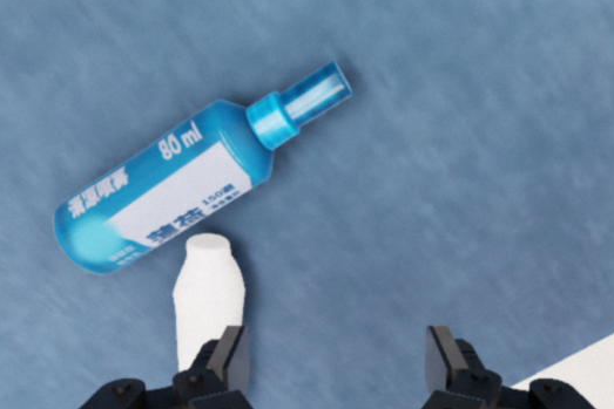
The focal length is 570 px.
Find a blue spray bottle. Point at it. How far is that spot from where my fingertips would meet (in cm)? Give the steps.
Where the fingertips would meet: at (337, 351), depth ~ 20.6 cm
Blue spray bottle: at (89, 238), depth ~ 27.8 cm
Ahead = object depth - fingertip depth = 27.8 - 20.6 = 7.2 cm
Right of the fingertips ~ -12.0 cm
Down from the fingertips ~ -4.2 cm
Distance = sqrt(ahead**2 + right**2 + down**2) = sqrt(7.2**2 + (-12.0)**2 + (-4.2)**2) = 14.6 cm
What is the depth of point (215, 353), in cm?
17.8
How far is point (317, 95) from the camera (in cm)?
26.0
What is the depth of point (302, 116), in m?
0.264
